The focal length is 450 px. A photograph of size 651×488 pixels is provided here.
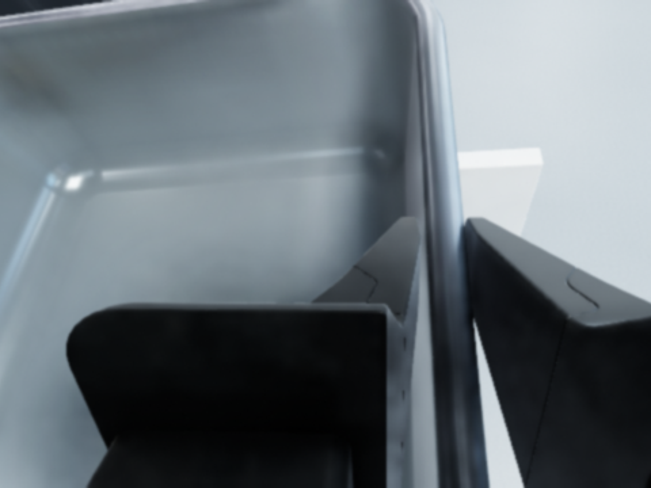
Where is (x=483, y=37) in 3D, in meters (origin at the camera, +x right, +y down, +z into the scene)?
(0.373, -0.487, 1.041)

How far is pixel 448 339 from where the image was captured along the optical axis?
0.298 feet

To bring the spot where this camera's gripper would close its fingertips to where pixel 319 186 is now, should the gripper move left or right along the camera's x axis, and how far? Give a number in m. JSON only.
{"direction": "left", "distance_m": 0.029}

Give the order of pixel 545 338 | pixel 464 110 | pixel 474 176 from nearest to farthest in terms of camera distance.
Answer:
pixel 545 338 < pixel 474 176 < pixel 464 110

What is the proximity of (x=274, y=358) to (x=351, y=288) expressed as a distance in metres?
0.030

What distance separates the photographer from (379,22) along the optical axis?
0.167 m

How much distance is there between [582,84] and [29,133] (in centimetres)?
100.9

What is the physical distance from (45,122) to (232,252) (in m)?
0.112

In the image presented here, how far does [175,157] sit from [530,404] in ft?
0.700

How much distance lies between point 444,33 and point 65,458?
206 mm

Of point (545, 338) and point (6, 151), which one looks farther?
point (6, 151)

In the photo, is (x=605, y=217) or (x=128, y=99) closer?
(x=128, y=99)

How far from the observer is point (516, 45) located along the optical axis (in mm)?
1007

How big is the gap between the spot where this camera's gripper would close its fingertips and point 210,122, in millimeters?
149

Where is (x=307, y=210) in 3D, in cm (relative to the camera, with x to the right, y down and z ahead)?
(-0.8, -1.6, 21.4)

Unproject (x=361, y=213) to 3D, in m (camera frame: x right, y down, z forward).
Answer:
(0.017, -0.014, 0.207)

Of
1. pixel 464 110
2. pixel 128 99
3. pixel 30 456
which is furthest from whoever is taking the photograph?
pixel 464 110

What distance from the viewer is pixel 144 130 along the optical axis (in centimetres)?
23.1

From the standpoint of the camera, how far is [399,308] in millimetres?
62

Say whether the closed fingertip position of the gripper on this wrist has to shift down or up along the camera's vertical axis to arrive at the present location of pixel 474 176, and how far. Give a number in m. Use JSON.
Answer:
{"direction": "up", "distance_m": 0.047}

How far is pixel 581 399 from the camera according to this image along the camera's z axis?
0.055 m

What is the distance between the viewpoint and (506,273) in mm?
77

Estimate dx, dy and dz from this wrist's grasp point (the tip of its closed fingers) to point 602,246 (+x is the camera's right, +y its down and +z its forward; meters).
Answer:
(0.456, 0.005, 0.641)

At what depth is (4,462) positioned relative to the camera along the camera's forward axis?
18.8cm

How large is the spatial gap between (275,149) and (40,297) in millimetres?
129

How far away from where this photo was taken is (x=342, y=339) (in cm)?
3.8
